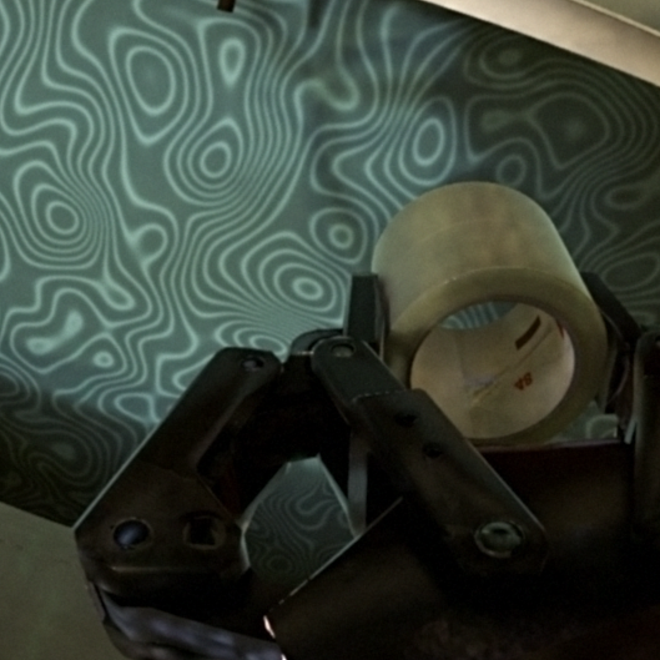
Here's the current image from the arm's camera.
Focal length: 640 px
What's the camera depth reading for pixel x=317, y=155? The camera is 21.6 centimeters from pixel x=317, y=155.
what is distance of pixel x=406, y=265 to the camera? Roughly 14.9 centimeters from the viewpoint.
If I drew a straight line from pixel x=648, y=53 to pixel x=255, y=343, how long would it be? About 18.7 centimeters.
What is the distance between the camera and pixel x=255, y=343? 26.0 centimeters, roughly.
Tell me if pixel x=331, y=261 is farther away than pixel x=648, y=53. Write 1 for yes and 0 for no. 1
